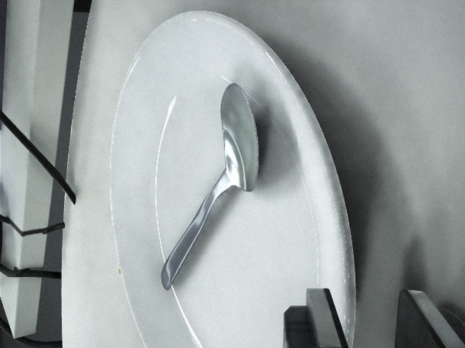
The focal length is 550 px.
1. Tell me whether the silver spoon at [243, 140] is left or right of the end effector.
left
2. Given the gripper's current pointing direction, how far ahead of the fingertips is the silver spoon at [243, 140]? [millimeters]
64
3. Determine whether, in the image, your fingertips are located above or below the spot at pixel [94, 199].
below
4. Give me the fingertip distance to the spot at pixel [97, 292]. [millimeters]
298
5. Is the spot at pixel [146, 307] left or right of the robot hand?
left
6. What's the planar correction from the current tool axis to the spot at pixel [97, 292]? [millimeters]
149 to the left, 98 down
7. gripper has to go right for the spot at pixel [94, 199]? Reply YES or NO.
NO
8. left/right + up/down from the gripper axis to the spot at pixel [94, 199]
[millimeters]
146 to the left, 24 down
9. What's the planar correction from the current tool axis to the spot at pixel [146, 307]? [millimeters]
90 to the left, 59 down
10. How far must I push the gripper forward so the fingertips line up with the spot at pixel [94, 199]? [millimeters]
235
